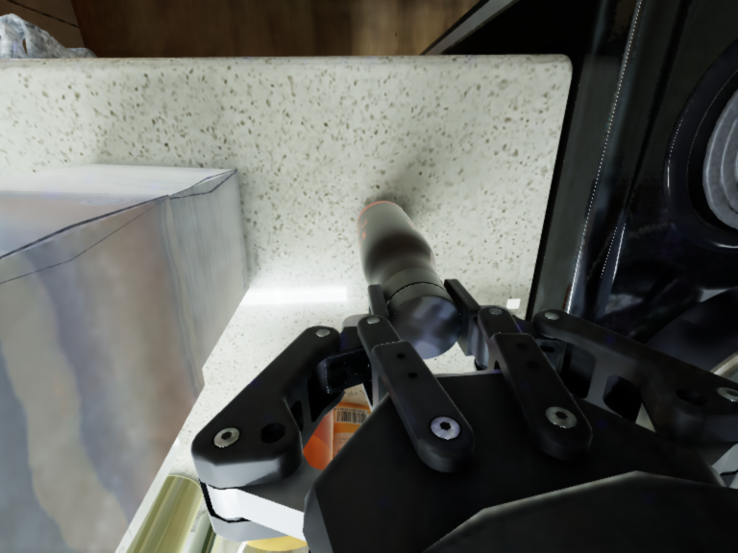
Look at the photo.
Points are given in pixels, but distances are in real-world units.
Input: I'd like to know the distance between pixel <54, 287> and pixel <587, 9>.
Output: 35.2 cm
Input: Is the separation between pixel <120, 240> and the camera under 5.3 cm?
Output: no
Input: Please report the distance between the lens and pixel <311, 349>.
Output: 10.7 cm
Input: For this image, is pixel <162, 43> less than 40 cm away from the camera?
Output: no
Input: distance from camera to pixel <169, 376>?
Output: 15.5 cm
